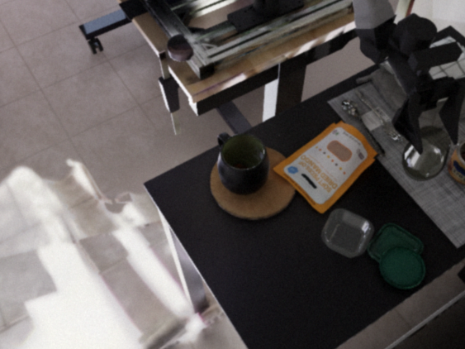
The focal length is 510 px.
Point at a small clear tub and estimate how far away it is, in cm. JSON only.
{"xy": [338, 231], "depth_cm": 103.4}
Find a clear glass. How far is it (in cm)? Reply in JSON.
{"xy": [436, 161], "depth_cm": 100.8}
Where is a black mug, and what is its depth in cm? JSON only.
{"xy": [239, 153], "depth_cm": 107.6}
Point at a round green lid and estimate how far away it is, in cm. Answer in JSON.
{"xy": [399, 263], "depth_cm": 99.0}
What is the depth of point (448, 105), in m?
1.000
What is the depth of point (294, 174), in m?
1.090
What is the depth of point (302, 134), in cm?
116.2
